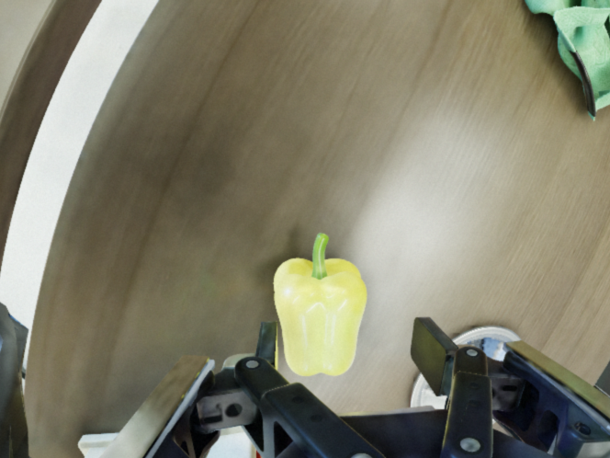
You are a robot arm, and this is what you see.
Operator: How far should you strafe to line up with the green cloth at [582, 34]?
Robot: 171 mm right, more or less.
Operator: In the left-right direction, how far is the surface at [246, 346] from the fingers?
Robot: 51 mm left, approximately.
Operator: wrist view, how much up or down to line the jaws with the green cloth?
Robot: You need 187 mm up.
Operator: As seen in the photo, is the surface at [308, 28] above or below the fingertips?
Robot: In the photo, the surface at [308, 28] is above the fingertips.
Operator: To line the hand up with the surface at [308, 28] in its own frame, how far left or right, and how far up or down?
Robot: Shift 16 mm left and 156 mm up.
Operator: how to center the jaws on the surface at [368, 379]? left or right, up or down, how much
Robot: It needs 25 mm right and 51 mm down.
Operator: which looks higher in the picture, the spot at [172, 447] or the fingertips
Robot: The fingertips are higher in the picture.
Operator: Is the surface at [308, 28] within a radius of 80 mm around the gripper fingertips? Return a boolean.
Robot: false
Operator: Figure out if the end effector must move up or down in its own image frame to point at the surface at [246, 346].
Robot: Down in the wrist-cam view.
